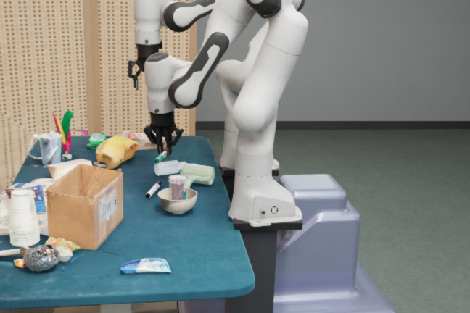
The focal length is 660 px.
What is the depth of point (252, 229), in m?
1.95
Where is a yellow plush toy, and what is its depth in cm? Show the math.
Pixel: (112, 159)
Opposite edges: (93, 164), (133, 139)
Apparent size = √((133 − 93)² + (164 − 139)²) = 47 px
Actual size ≈ 17.7 cm
Distance = focal length × actual size / apparent size = 660 × 17.7 / 47 = 248.6 cm
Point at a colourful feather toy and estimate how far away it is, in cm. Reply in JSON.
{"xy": [65, 122], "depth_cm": 251.6}
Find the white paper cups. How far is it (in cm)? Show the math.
Pixel: (19, 230)
Opposite edges: (10, 218), (36, 216)
Apparent size = √((36 − 10)² + (218 − 216)²) = 26 px
Actual size ≈ 6.6 cm
Distance = focal length × actual size / apparent size = 660 × 6.6 / 26 = 167.5 cm
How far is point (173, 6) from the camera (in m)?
2.21
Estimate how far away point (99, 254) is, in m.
1.74
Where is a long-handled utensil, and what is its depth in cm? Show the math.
Pixel: (46, 253)
Opposite edges: (29, 248), (31, 270)
Apparent size = √((31 − 29)² + (270 − 248)²) = 22 px
Actual size ≈ 5.4 cm
Distance = focal length × actual size / apparent size = 660 × 5.4 / 22 = 162.0 cm
